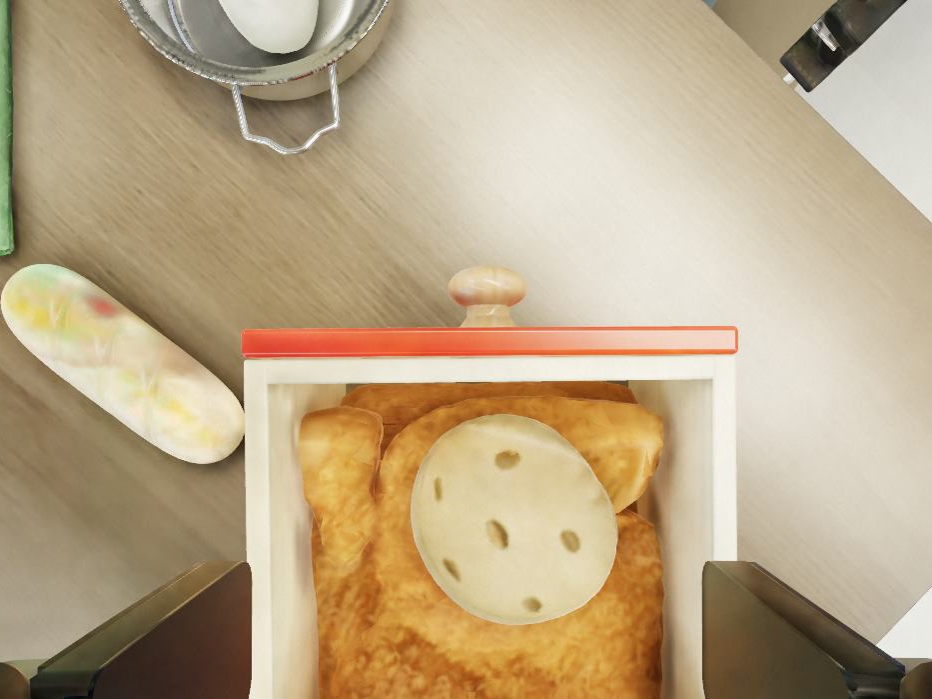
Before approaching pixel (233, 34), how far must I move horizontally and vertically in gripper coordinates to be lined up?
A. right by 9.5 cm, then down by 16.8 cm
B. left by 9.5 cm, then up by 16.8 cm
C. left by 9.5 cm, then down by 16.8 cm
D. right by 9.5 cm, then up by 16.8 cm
B
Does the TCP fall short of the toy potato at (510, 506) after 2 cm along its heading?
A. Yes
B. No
A
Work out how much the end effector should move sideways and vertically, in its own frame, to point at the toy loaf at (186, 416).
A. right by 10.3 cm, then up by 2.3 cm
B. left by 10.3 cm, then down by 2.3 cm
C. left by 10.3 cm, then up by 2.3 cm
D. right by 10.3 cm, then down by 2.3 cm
C
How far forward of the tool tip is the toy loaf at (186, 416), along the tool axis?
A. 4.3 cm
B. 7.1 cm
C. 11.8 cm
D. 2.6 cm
C
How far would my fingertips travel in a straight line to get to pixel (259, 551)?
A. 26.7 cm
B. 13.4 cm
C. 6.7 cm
C
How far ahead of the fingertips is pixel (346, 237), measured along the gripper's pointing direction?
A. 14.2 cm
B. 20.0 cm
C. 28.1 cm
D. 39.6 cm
A
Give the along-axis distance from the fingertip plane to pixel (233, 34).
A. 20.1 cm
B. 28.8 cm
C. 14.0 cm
C
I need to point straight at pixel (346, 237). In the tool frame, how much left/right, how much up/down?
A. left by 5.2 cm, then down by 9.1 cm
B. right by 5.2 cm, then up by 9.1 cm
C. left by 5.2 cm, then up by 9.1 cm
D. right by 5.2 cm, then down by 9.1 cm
C
